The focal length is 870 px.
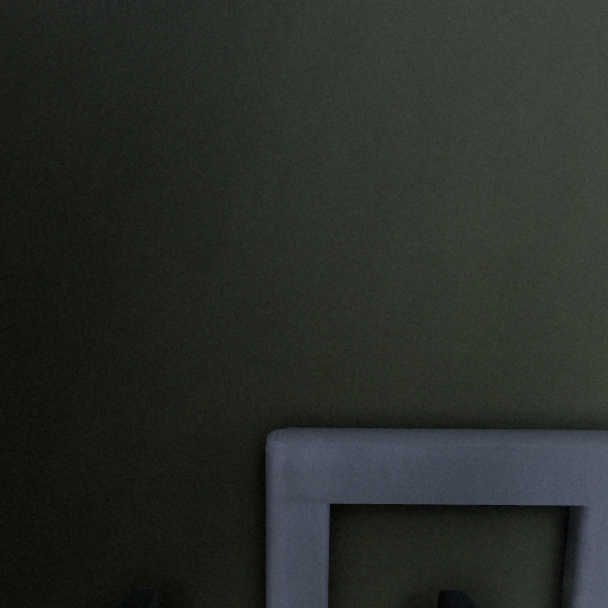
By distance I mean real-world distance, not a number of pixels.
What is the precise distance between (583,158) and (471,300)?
0.021 meters

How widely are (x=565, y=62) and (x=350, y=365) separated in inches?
1.73

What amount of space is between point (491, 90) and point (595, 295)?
28mm

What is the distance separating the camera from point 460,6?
9.9cm

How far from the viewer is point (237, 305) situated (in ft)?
0.353

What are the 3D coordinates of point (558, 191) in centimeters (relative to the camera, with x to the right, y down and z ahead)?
(3.0, -1.3, 10.4)

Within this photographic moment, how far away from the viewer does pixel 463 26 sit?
0.328 feet

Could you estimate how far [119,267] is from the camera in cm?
10.6

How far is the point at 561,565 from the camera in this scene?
116 mm

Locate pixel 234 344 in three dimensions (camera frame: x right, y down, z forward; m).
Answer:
(-0.009, 0.005, 0.109)

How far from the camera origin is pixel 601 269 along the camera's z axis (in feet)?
0.350

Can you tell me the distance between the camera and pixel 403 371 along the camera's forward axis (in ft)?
0.360

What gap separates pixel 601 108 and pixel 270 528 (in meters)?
0.064

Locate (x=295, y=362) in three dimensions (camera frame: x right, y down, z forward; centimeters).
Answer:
(-0.1, 0.7, 10.9)

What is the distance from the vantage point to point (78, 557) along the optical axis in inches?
4.55

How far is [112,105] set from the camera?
0.102 meters
